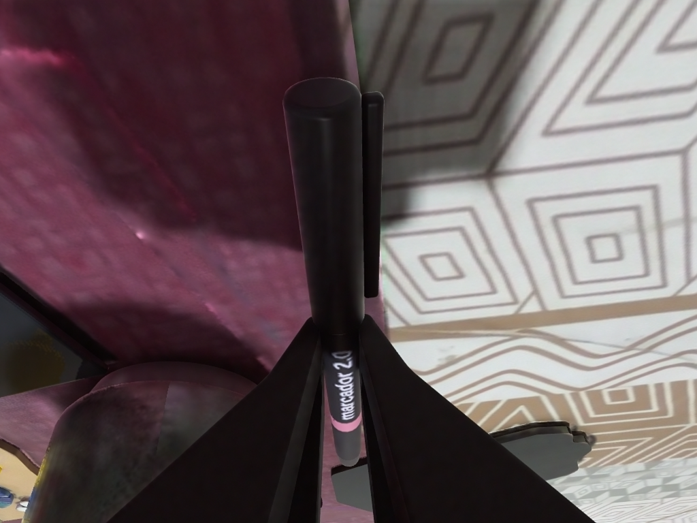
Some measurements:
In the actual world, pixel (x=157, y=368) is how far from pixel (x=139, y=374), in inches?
0.3

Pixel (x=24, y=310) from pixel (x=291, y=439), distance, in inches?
4.9

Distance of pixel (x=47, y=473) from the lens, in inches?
5.9

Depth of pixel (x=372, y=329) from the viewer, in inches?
4.0

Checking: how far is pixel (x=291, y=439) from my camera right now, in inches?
2.5

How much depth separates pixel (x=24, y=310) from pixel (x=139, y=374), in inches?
1.1

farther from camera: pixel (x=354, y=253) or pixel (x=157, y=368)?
pixel (x=157, y=368)

